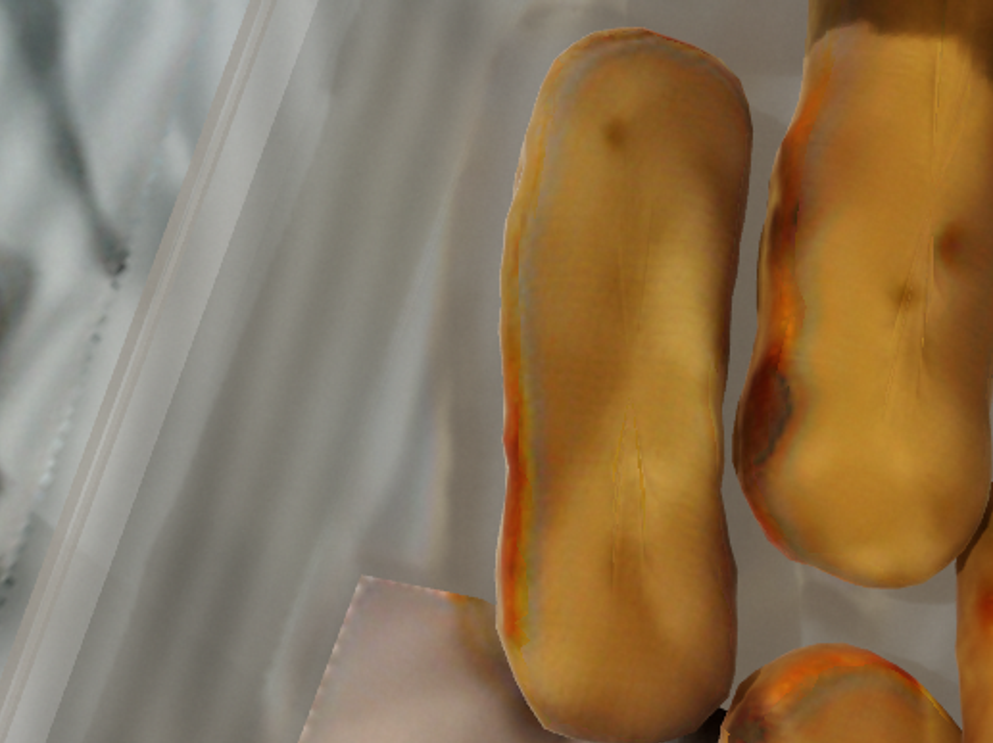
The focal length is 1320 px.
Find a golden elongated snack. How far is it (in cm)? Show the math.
Pixel: (653, 363)
Opposite edges: (503, 383), (725, 389)
Size in the image = √((725 - 503)² + (389 - 383)²) = 222 px
Physical size ≈ 3.6 cm
Distance from the camera = focal length × physical size / size in the image = 1320 × 3.6 / 222 = 21.4 cm
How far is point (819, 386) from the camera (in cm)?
21.0
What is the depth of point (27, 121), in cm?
22.0
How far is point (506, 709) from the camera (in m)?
0.23
